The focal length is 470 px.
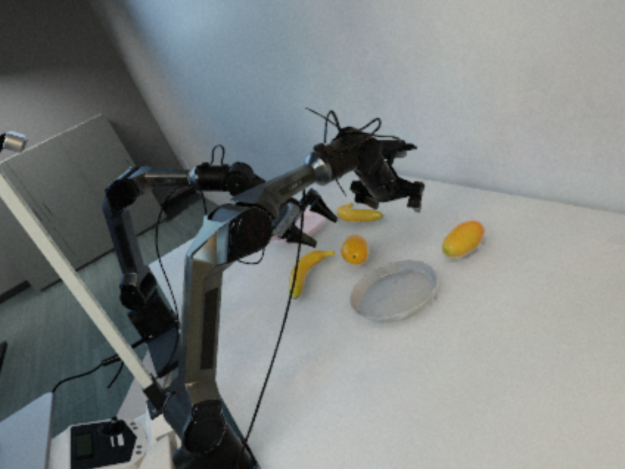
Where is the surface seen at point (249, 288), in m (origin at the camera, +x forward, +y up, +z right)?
(1.233, -0.142, -0.166)

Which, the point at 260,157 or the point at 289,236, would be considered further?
the point at 260,157

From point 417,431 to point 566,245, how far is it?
46.6 cm

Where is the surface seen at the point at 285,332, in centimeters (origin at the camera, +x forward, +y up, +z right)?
(99.8, -20.9, -5.8)

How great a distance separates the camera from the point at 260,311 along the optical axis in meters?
1.110

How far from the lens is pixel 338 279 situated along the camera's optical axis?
1.094 metres

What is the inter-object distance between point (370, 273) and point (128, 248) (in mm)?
574

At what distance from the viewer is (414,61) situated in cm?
113.7

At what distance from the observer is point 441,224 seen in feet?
3.668

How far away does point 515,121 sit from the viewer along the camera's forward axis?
98.2 cm

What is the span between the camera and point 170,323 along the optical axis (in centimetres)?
121.3

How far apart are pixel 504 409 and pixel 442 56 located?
0.761 meters

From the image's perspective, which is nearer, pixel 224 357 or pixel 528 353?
pixel 528 353

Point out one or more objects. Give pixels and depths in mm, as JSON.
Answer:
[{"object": "gray plate", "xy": [397, 303], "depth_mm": 926}, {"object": "yellow banana", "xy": [344, 211], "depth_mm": 1317}]

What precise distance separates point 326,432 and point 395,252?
1.589 feet

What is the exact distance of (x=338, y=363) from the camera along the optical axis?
0.849m

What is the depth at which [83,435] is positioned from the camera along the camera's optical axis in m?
0.932

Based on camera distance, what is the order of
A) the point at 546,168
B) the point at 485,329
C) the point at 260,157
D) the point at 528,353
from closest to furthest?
the point at 528,353, the point at 485,329, the point at 546,168, the point at 260,157
